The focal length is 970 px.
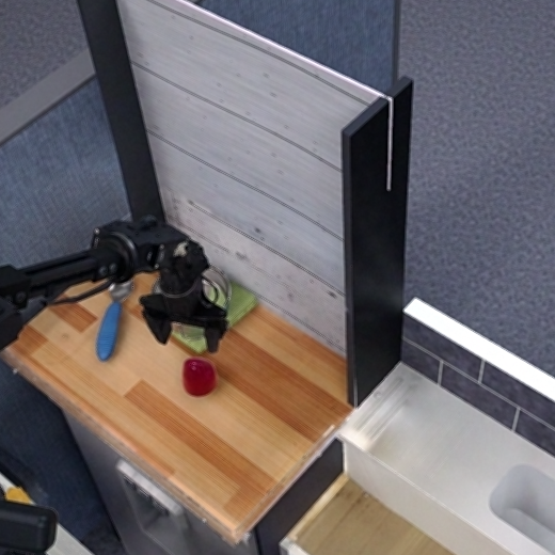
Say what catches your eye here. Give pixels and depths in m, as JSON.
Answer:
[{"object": "spoon", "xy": [108, 326], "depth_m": 1.171}]

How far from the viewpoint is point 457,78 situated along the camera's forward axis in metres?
2.367

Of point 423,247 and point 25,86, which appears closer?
point 423,247

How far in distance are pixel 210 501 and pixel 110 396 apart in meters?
0.186

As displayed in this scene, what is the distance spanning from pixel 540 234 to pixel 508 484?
41.85 inches

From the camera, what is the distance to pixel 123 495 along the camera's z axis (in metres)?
1.339

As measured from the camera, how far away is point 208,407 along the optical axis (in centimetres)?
111.0

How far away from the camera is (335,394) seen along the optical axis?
3.640ft

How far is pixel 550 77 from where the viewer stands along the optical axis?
2346 millimetres

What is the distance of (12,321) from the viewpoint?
2.398ft

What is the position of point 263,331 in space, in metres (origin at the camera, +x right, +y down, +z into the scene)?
(-0.018, 0.066, 1.174)

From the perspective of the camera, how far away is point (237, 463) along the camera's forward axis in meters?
1.061

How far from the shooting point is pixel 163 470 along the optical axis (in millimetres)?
1062

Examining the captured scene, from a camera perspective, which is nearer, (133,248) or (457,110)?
(133,248)

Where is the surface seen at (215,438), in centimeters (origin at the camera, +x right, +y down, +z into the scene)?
(-7.0, 18.1, 108.3)

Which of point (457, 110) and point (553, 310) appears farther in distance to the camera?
point (457, 110)

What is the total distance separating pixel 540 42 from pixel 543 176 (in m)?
0.474

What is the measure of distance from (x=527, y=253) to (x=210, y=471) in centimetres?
114.3
